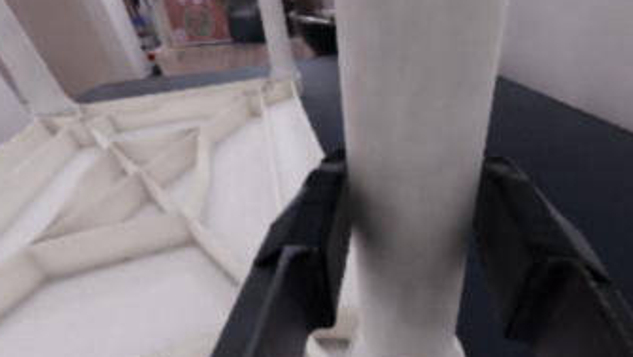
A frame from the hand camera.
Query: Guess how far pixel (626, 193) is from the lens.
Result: I'd estimate 25 cm.
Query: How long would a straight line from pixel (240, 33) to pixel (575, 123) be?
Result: Estimated: 107 cm.
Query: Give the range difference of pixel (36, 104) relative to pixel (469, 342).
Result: 34 cm behind.
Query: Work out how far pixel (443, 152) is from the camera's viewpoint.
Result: About 6 cm.
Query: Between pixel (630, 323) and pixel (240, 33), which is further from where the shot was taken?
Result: I'd go with pixel (240, 33).
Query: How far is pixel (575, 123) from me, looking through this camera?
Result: Depth: 37 cm.
